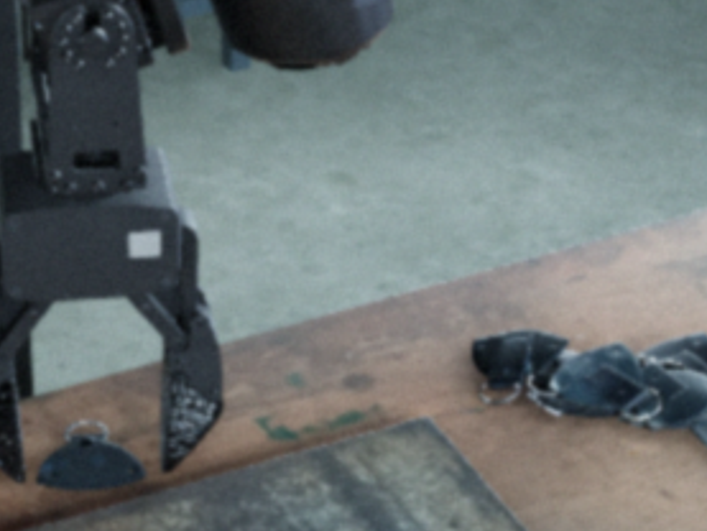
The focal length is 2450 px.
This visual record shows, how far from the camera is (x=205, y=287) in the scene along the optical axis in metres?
2.78

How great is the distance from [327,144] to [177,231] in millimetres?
1988

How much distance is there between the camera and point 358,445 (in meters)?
1.19

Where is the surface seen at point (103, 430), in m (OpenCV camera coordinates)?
(-0.124, 0.082, 1.212)

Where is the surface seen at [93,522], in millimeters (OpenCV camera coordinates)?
(-121, 119, 1133)

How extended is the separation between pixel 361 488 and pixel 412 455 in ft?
0.12

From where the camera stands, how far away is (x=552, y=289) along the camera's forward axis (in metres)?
1.34

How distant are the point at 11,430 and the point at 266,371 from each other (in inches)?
6.74

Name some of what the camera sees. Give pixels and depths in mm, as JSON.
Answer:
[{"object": "riveted leather fob", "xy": [77, 455], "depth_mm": 1192}]

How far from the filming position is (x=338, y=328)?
1.30 m

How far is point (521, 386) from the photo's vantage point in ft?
4.11

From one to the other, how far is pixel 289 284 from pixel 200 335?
1.66 meters

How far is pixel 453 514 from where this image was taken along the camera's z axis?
1149 millimetres

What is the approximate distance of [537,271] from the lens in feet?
4.46

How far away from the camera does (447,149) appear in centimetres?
306.6
